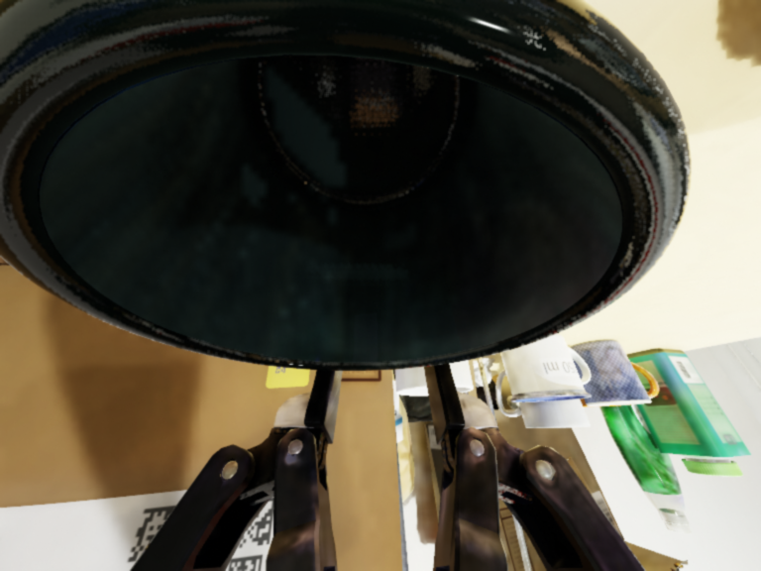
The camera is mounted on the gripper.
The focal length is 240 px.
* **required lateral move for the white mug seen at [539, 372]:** Right
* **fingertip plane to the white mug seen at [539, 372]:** 9.9 cm
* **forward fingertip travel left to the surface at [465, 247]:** 0.9 cm
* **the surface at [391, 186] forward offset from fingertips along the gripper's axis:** 5.8 cm
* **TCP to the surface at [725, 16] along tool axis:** 4.6 cm
